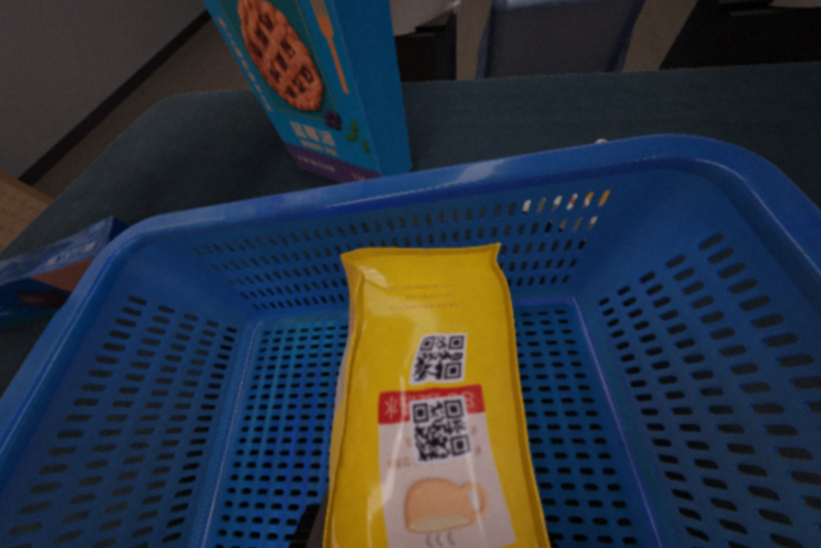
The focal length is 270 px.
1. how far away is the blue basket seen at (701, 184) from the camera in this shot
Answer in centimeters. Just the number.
11.9
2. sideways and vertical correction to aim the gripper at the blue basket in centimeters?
12.8 right, 13.5 up
